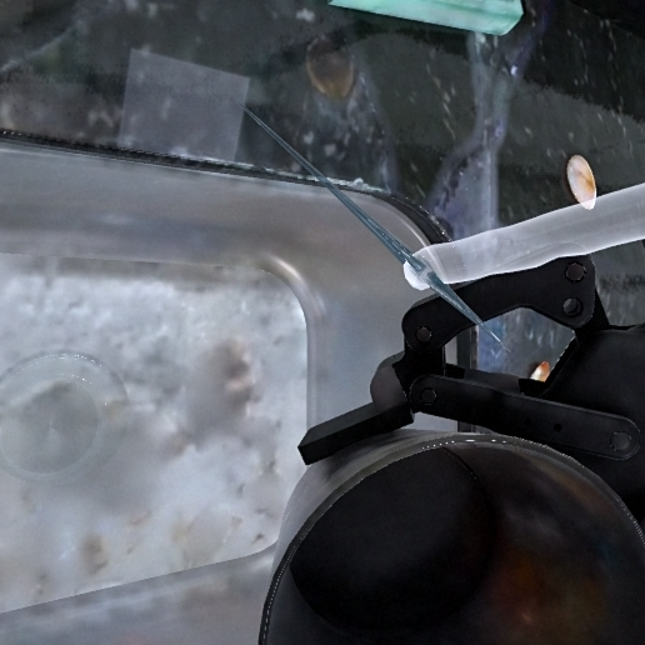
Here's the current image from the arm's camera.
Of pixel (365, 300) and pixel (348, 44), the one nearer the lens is pixel (348, 44).
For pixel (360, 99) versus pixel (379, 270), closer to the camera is pixel (360, 99).
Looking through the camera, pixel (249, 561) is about 55.0 centimetres away.
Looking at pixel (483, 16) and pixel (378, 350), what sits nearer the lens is pixel (483, 16).
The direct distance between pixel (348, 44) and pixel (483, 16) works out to 10.9 centimetres.
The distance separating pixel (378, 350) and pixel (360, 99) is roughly 20.8 centimetres.
